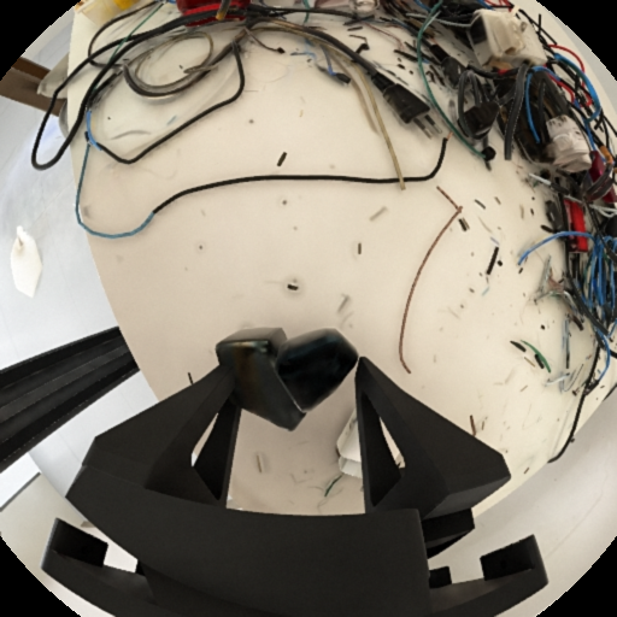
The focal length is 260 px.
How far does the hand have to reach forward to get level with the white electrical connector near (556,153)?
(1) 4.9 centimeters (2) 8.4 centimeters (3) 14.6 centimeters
2

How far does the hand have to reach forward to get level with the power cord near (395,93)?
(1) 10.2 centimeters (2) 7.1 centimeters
1

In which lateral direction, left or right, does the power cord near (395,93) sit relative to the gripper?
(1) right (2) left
1

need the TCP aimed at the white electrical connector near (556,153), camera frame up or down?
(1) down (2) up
2

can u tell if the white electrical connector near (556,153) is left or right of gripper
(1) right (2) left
1

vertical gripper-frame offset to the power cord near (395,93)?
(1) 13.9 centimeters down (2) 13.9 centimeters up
2

